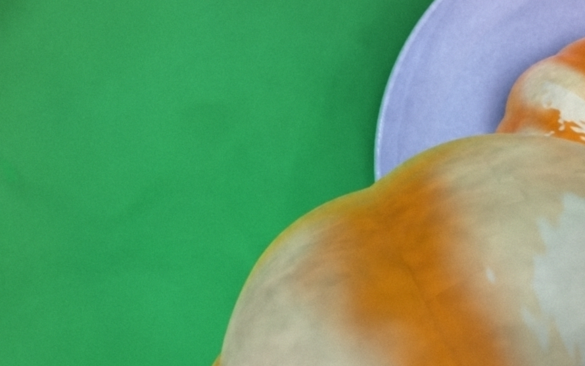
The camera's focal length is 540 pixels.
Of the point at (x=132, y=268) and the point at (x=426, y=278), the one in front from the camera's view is the point at (x=426, y=278).
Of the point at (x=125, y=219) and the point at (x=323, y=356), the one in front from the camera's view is the point at (x=323, y=356).
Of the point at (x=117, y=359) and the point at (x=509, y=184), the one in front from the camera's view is the point at (x=509, y=184).
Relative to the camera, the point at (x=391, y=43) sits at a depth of 25.3 cm.
